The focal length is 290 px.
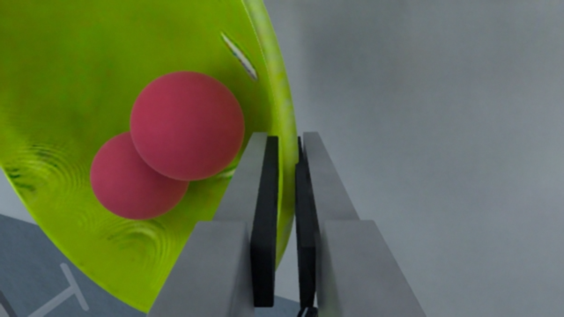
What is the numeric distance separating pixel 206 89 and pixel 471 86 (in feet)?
0.56

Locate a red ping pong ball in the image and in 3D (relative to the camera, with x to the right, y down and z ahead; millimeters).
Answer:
(166, 118), at (-35, -12, 88)

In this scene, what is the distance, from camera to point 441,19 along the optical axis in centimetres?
17.7

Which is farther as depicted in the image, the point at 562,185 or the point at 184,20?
the point at 562,185

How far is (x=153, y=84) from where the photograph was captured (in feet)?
0.31

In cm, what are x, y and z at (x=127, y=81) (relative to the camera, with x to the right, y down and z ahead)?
(-7.4, -3.7, 14.0)

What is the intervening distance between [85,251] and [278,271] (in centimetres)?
23.0

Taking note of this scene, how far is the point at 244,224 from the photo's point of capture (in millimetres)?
37

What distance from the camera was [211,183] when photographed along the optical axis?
0.14m

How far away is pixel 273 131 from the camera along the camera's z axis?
0.10 metres

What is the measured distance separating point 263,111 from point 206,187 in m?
0.05

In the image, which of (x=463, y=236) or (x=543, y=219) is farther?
(x=463, y=236)

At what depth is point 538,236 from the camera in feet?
0.65

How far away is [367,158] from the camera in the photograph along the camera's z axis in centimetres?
23.2

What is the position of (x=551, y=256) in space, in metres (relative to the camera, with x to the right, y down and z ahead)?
(0.184, 0.067, 0.200)

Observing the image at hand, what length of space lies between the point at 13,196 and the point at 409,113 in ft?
2.57

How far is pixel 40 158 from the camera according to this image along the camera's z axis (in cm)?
14.1

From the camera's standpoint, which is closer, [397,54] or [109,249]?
[109,249]
